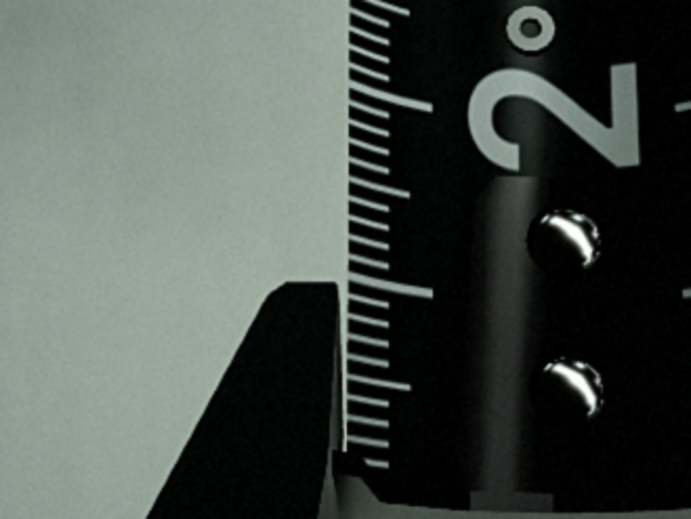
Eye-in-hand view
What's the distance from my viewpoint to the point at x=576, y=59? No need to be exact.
4 in
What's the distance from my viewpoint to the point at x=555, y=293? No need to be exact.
4 in
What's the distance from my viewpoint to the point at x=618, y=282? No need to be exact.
4 in
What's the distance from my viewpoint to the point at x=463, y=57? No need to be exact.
4 in
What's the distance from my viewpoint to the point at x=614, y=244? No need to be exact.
4 in
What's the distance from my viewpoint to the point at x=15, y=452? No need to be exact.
14 in
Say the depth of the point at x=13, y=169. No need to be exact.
15 in
